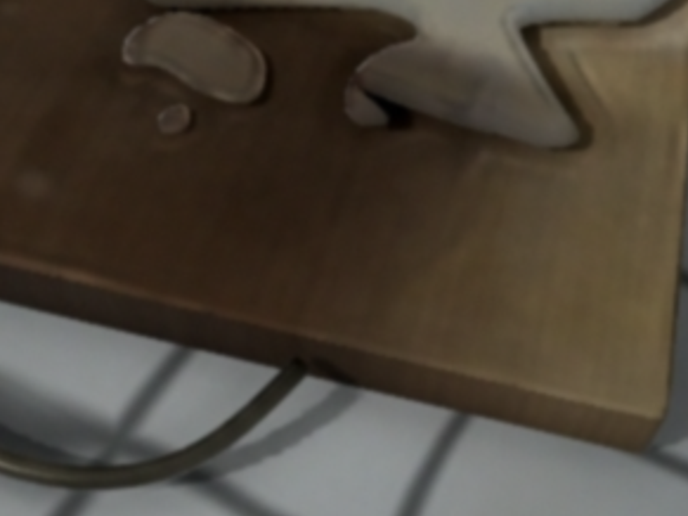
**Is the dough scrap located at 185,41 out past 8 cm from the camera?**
Yes

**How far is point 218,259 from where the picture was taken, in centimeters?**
17

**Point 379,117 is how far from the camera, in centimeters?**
18

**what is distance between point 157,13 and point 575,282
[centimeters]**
10

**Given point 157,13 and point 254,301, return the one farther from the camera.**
point 157,13

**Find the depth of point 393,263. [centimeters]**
17

